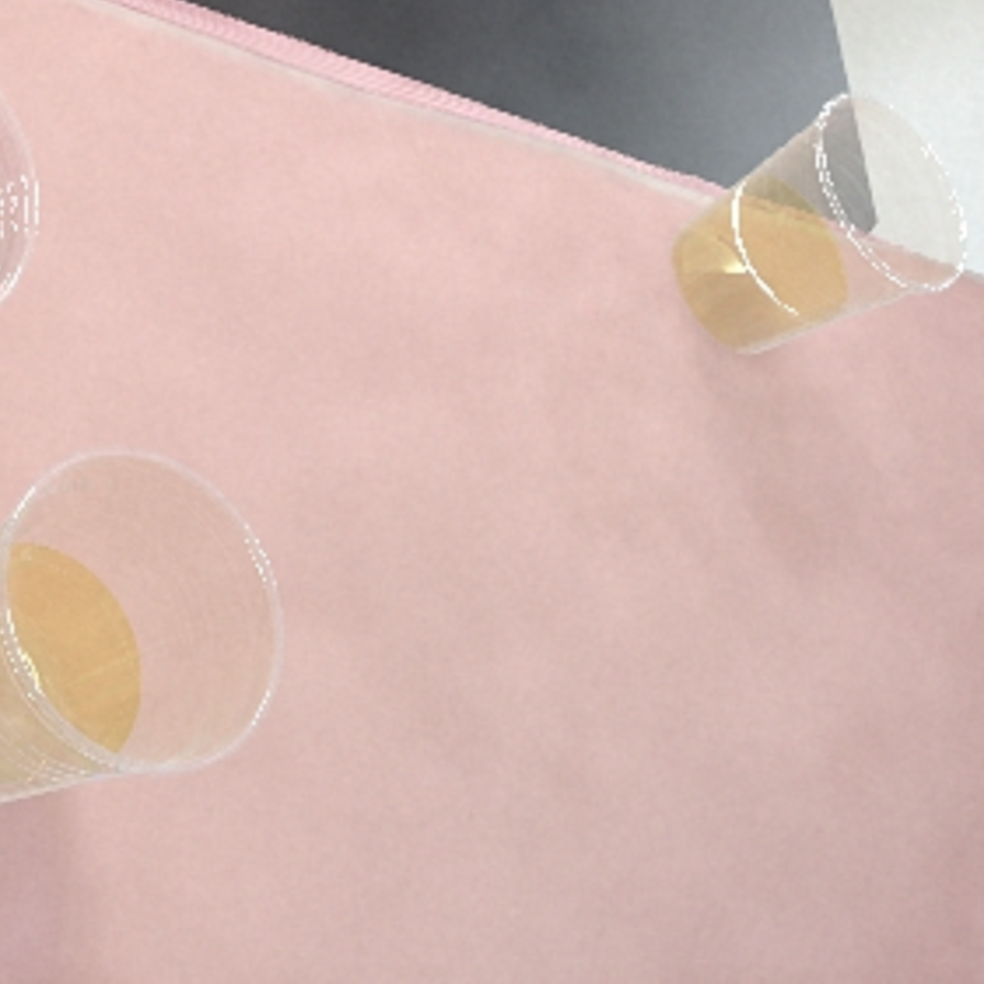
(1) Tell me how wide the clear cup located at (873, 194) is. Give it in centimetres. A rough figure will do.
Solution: 5
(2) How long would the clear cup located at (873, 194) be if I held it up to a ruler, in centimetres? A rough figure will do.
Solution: 9
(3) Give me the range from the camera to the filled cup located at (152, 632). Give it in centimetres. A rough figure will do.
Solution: 48
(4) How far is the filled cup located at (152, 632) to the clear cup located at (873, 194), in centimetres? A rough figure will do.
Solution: 33
